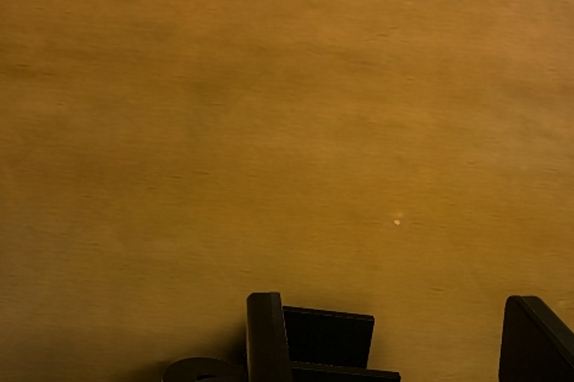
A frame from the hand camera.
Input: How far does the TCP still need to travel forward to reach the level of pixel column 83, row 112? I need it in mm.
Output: 46 mm
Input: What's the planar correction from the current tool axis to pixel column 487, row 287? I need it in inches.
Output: Right 1.5 in / down 0.5 in
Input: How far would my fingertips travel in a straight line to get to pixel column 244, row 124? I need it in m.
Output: 0.065 m
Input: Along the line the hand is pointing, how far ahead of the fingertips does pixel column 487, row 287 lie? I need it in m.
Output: 0.049 m
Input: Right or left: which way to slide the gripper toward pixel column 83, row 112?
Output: Left
